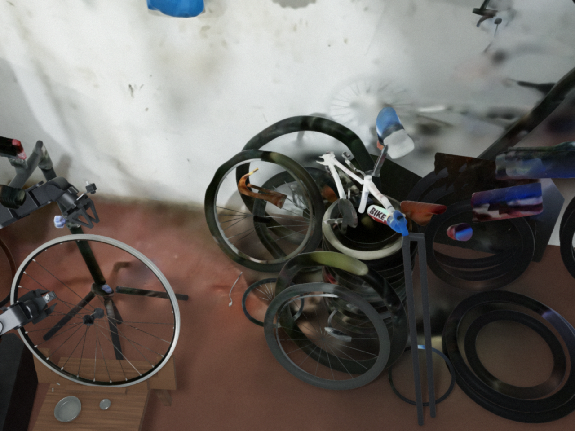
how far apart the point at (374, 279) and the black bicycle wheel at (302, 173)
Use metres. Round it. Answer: approx. 0.7 m
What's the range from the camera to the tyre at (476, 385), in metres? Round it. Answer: approx. 2.4 m
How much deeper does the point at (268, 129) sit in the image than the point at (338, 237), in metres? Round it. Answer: approx. 0.4 m
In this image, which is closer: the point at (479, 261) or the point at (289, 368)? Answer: the point at (289, 368)
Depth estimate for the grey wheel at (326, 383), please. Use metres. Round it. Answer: approx. 2.5 m
